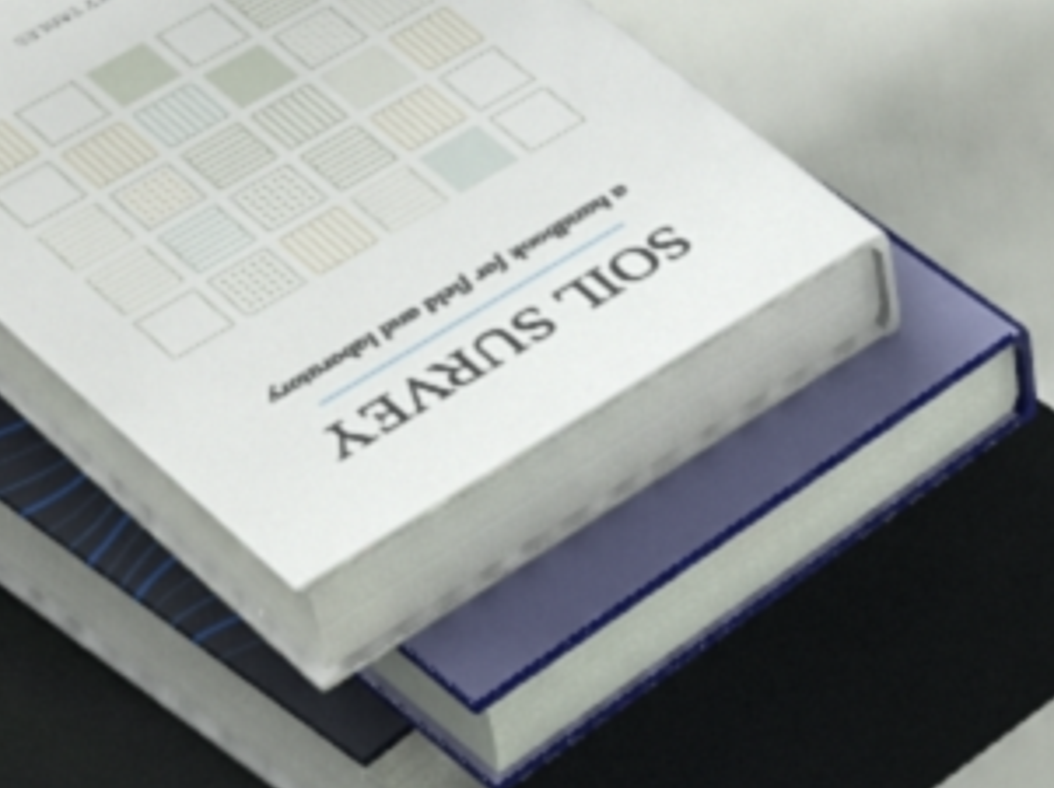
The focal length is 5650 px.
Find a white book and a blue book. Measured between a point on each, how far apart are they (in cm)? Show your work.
White book: pixel (488, 190), depth ≈ 144.3 cm
Blue book: pixel (653, 579), depth ≈ 139.6 cm
Difference across the image ≈ 10.9 cm
Depth difference = 144.3 - 139.6 = 4.7 cm
Distance = √(difference across the image² + depth difference²) = √(10.9² + 4.7²) = 11.9 cm
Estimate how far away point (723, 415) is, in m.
1.430
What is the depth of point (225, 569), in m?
1.395
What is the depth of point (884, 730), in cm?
146.5
